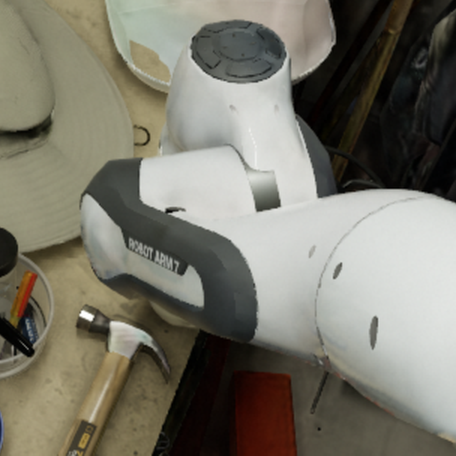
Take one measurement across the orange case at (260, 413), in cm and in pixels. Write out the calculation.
Physical size ≈ 11.4 cm
Opposite edges: (228, 413), (293, 413)
Apparent size = 293 - 228 = 65 px
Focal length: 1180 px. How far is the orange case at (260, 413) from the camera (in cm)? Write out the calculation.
Distance = focal length · physical size / apparent size = 1180 · 11.4 / 65 = 207.0 cm
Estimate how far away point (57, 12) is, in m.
1.31
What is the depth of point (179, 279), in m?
0.70
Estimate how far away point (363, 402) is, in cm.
209.0
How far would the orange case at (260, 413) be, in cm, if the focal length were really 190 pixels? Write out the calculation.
Distance = focal length · physical size / apparent size = 190 · 11.4 / 65 = 33.3 cm
